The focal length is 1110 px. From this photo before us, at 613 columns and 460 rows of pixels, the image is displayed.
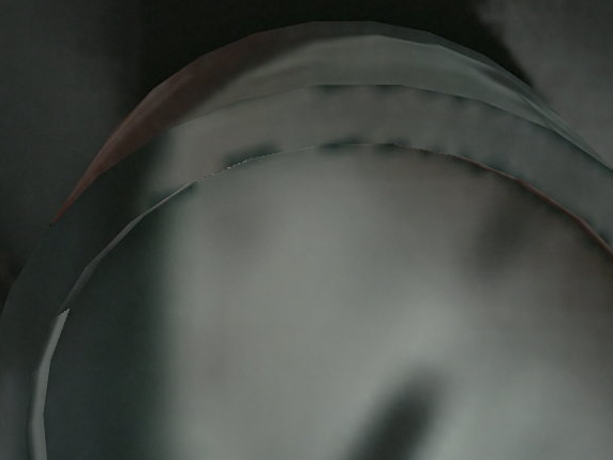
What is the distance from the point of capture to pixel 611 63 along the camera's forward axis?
0.147m

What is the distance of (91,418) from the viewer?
11.4 centimetres

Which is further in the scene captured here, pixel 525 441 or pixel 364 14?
pixel 364 14

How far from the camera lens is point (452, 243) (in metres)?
0.108

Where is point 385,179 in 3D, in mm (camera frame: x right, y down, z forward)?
(7, -5, 106)

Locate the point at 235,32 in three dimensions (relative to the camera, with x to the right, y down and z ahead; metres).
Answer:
(-0.009, -0.026, 0.146)

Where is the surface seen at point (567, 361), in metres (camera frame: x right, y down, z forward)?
(0.026, 0.013, 0.112)

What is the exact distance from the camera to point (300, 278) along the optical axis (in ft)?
0.358

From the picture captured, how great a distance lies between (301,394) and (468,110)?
33 mm

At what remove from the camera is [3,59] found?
0.146 meters

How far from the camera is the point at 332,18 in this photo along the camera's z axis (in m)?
0.145

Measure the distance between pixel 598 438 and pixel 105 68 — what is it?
7.8 cm

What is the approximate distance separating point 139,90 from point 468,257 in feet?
0.193

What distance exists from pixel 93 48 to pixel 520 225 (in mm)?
66

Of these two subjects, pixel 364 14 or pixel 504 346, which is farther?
pixel 364 14

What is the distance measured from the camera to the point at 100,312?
110 mm

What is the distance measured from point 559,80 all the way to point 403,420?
57mm

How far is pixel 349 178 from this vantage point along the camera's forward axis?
10.6cm

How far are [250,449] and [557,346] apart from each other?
3.3cm

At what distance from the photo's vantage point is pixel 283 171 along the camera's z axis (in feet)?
0.346
